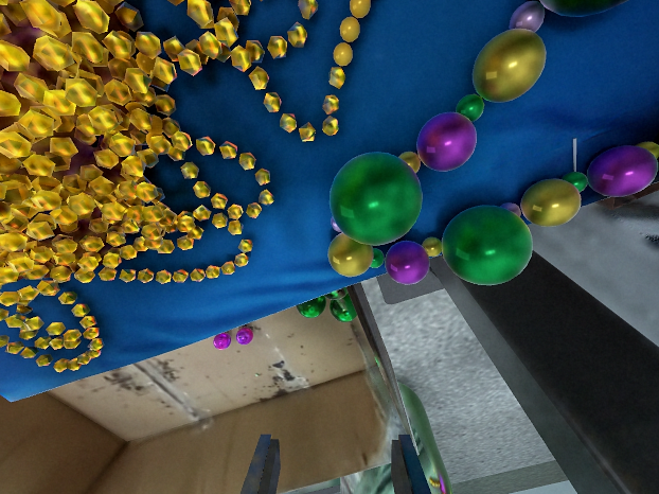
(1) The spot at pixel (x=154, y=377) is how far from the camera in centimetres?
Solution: About 55.9cm.
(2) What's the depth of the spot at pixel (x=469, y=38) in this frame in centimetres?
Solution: Approximately 13.7cm.
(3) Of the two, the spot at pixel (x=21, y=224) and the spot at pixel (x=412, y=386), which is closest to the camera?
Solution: Looks like the spot at pixel (x=21, y=224).
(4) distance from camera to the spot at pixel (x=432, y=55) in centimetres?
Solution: Approximately 14.0cm.
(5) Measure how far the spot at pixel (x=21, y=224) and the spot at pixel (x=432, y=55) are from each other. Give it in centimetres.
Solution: I get 22.1cm.
